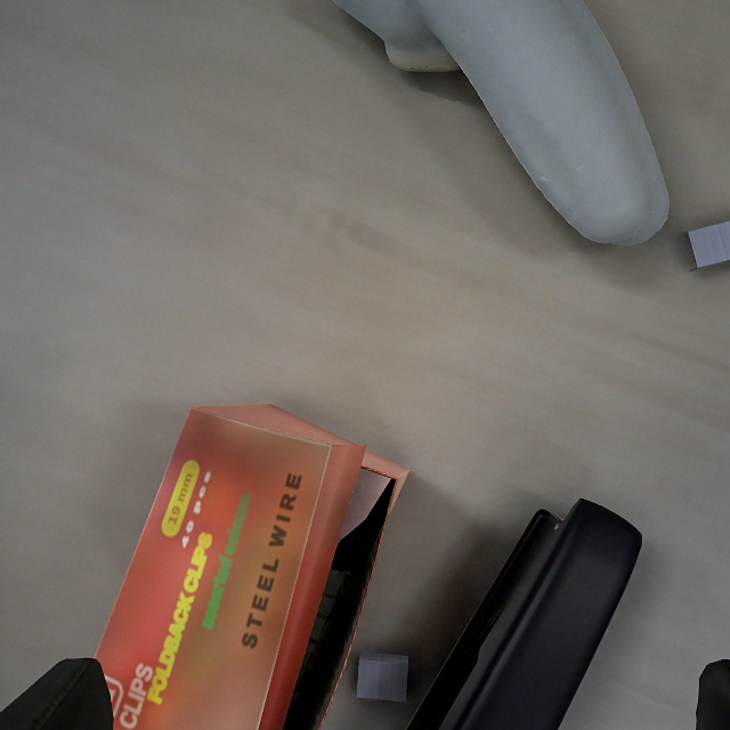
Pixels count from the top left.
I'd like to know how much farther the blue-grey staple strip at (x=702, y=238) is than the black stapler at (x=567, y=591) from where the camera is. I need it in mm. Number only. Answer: 32
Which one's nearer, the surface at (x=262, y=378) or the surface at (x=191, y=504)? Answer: surface at (x=191, y=504)
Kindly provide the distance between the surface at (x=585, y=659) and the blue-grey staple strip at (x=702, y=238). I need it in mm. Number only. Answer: 136
